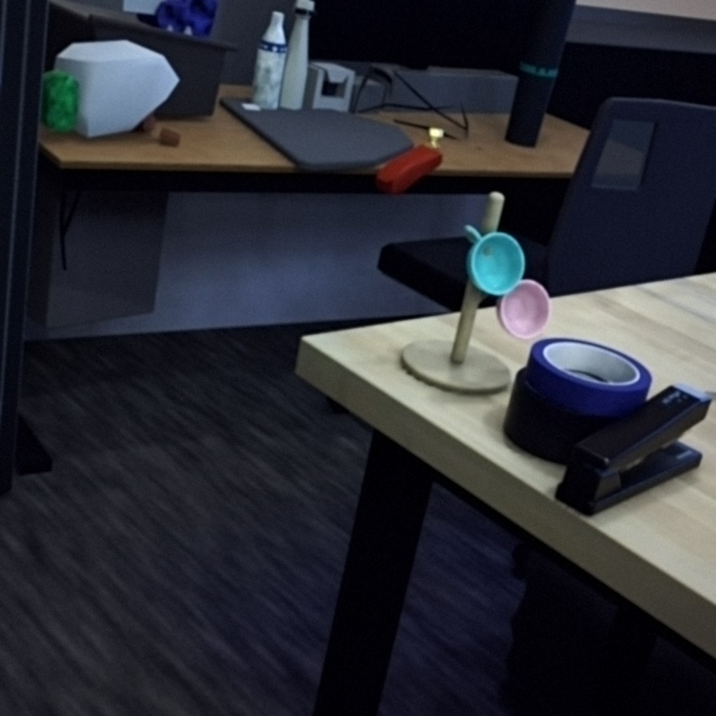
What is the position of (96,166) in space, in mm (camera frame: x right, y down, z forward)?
(-481, -351, 2118)

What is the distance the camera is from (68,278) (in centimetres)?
241.7

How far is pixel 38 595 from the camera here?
6.616 feet

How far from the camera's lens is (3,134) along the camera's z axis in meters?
1.849

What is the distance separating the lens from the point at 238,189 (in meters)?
2.340

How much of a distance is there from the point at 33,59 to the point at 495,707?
4.394ft

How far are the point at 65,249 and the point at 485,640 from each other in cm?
115.1

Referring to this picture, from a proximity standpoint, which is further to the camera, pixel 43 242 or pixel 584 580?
pixel 43 242

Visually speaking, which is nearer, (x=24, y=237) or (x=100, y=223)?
(x=24, y=237)

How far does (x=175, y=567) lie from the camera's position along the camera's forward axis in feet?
7.117

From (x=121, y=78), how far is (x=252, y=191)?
0.348 metres

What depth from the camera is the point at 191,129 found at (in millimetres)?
2478

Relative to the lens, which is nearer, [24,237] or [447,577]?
[24,237]

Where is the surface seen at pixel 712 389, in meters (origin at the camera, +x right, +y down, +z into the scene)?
(0.352, 0.032, 1.144)

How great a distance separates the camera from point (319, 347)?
1.058 meters

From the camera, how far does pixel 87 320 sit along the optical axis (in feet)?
8.191

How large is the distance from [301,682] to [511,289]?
1133 mm
